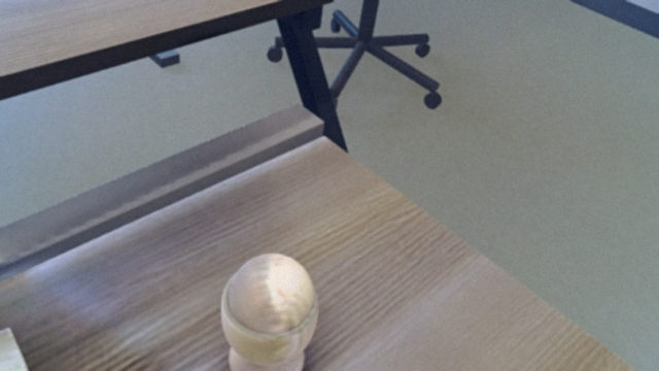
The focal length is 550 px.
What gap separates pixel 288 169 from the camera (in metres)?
0.439

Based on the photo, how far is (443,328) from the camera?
13.50 inches

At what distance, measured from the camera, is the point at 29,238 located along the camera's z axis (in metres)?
0.343

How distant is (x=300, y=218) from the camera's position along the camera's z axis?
15.70 inches

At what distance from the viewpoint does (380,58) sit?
190.4 centimetres

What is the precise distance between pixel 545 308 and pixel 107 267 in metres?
0.286

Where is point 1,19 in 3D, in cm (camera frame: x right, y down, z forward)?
(-18.2, -9.2, 30.4)

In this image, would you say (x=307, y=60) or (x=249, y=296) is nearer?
(x=249, y=296)

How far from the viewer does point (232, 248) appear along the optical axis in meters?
0.370

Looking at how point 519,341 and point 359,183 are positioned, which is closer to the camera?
point 519,341

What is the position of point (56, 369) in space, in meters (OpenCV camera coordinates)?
(-0.146, 0.098, 0.293)

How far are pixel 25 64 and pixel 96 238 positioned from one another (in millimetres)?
130

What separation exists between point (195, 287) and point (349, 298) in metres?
0.098

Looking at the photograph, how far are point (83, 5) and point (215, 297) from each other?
0.193m

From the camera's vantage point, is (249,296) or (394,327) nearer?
(249,296)

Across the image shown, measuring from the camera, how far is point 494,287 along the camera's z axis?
0.373m

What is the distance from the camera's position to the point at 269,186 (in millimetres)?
421
